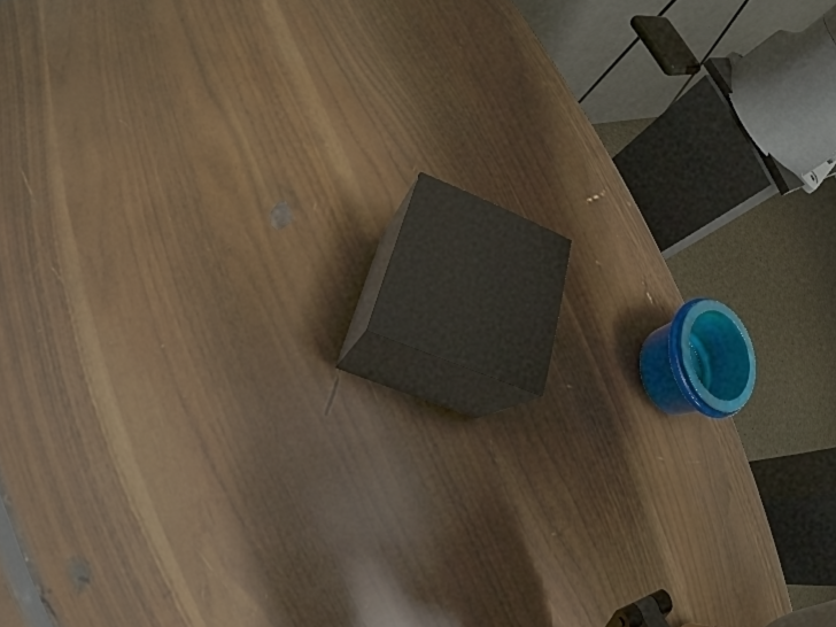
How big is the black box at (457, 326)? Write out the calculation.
Real size ≈ 11.1 cm
Edges: (431, 402), (501, 206)
Size in the image = sqrt((501 - 431)^2 + (402 - 206)^2) = 208 px
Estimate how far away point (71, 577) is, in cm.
23.5
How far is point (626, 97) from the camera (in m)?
1.532
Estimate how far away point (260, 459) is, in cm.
28.2
